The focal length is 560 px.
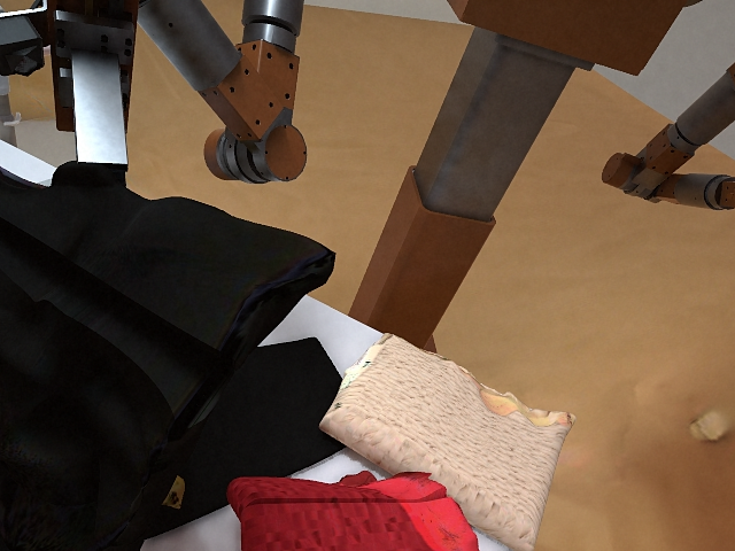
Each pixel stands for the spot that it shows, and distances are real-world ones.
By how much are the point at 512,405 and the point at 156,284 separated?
679mm

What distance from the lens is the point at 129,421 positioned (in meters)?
0.321

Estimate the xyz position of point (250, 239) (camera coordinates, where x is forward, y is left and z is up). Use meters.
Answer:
(0.298, 0.062, 0.019)

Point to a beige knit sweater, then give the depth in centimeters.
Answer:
(424, 417), 74.6 centimeters

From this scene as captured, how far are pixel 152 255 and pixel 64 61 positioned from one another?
0.131 meters

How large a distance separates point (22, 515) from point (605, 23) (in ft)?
2.554

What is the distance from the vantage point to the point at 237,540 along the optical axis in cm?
62.0

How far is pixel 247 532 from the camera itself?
20.10 inches

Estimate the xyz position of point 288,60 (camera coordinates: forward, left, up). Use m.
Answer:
(0.630, 0.089, 0.243)

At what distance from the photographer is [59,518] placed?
355 mm

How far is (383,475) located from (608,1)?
2.167 feet

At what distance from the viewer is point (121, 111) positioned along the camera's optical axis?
300 millimetres

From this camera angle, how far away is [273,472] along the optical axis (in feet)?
2.229

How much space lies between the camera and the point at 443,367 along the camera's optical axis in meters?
0.829

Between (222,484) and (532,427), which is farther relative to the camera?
(532,427)

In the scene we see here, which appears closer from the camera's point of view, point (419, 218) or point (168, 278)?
point (168, 278)

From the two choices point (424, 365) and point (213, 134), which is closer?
point (213, 134)

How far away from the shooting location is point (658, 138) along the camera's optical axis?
1.006 m
